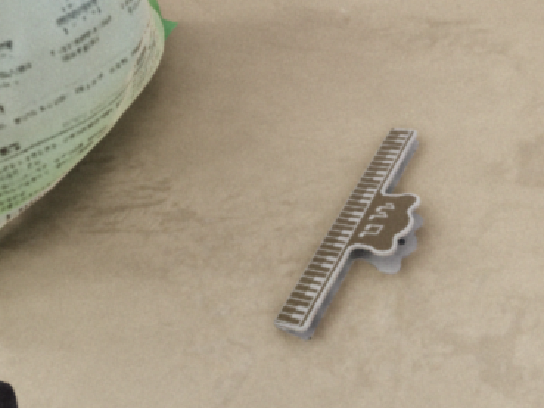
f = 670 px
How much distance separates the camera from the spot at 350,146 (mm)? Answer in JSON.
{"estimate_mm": 416}

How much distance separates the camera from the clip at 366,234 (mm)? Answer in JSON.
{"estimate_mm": 359}

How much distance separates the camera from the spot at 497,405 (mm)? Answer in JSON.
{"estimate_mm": 312}

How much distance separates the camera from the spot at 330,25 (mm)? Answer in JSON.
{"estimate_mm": 489}

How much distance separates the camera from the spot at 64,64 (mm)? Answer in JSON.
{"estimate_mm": 313}

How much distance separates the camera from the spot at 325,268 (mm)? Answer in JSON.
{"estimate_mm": 354}

